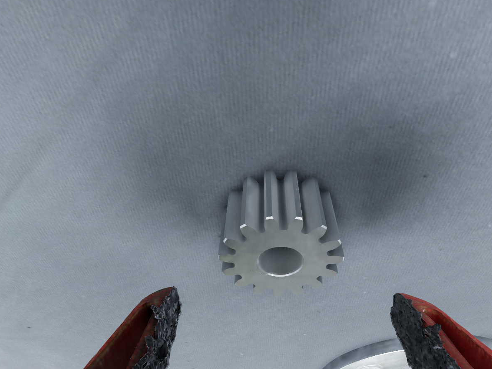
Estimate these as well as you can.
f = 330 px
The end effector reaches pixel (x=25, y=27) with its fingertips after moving seven centimetres left, eight centimetres up and one centimetre forward.
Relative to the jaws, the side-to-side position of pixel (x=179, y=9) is three centimetres left.
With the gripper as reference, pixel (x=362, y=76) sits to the right.
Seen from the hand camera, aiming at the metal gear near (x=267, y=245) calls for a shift up.
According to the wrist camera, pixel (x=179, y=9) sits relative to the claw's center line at eight centimetres up.
